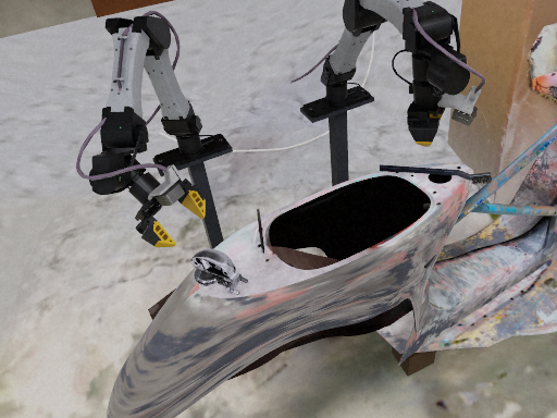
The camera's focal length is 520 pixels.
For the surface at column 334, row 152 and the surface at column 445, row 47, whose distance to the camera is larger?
the surface at column 334, row 152
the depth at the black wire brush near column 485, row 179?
1.1 m
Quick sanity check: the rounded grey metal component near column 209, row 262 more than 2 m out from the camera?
nope
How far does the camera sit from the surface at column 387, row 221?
1.3 m
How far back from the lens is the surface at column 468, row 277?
1.5 m
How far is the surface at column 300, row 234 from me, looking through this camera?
1.3 m
